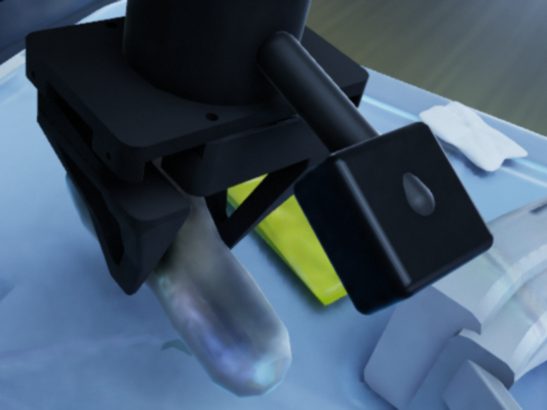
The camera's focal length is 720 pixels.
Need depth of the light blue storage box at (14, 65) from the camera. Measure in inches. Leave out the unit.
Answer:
19.2
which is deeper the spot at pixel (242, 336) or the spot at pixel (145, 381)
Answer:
spot at pixel (145, 381)
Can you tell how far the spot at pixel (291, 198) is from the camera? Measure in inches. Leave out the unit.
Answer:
16.3
